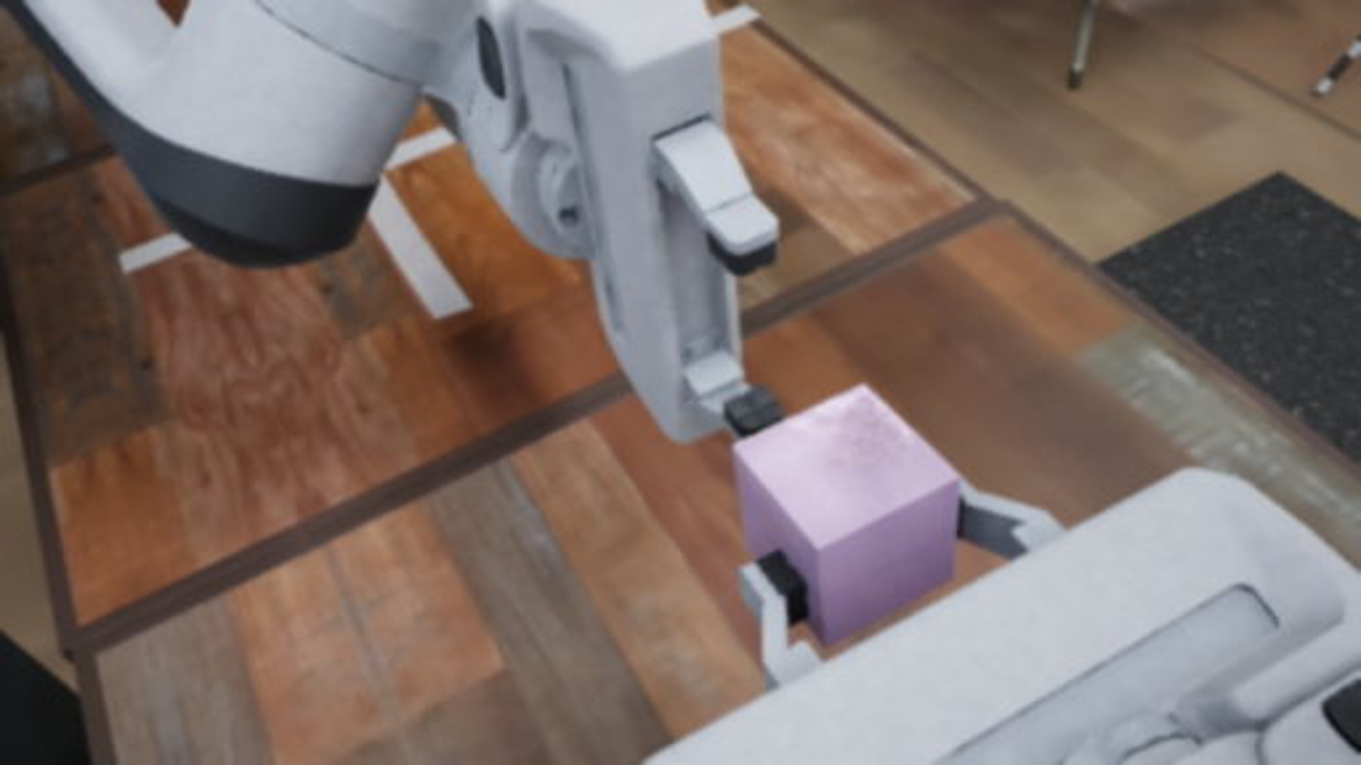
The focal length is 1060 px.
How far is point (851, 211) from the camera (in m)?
0.696
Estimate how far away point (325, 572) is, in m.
0.548
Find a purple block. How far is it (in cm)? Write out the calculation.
Pixel: (817, 511)
Endpoints: (800, 413), (904, 605)
Apparent span = sqrt((904 - 800)^2 + (605 - 413)^2) = 218 px
Actual span ≈ 6.8 cm
Distance from the camera = focal length * actual span / apparent span = 1060 * 6.8 / 218 = 33.1 cm
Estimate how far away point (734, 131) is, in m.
0.766
